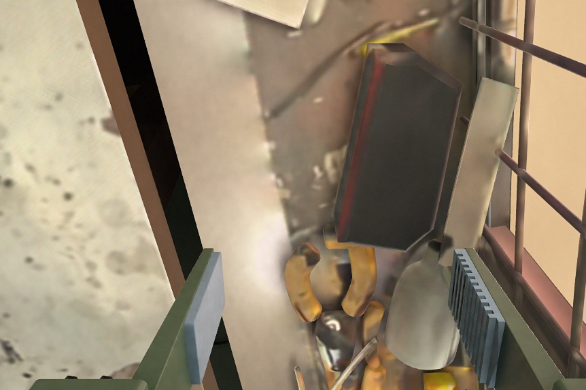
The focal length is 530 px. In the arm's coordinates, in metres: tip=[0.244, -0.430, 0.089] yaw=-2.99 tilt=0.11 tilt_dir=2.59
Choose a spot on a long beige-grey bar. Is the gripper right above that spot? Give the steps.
Long beige-grey bar: at (502, 104)
Going straight down, the gripper lands at: (316, 169)
Gap right in the picture ≈ 0.078 m
Gap up in the picture ≈ 0.048 m
Picture right, in the arm's axes = (cos(yaw), sin(yaw)) = (cos(-2.99), sin(-2.99)) = (-0.989, -0.151)
Picture up, in the arm's axes = (-sin(yaw), cos(yaw)) = (0.151, -0.989)
Move = gap right × picture right + gap up × picture up = 0.078 × (-0.989, -0.151) + 0.048 × (0.151, -0.989) = (-0.070, -0.059) m
Target = tip + move = (0.244, -0.430) + (-0.070, -0.059) = (0.174, -0.489) m
Length of the move = √((-0.070)² + (-0.059)²) = 0.092 m
Lined up (within 0.02 m)? 0.092 ≥ 0.02, so no
